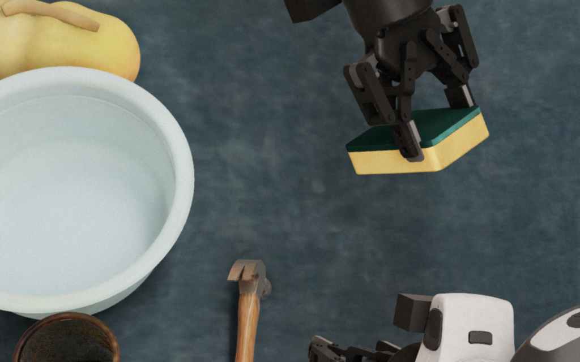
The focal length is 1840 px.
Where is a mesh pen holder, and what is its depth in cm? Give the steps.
Location: (113, 341)
Edge pixels: (21, 336), (115, 336)
Span in pixels = 115 - 21 = 94 px
Real span ≈ 8.5 cm
Distance from the camera = focal length * real span / span in pixels = 1840 * 8.5 / 94 = 166.4 cm
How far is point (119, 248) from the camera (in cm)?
179.2
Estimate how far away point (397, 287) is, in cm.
174.9
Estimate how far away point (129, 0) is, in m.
1.950
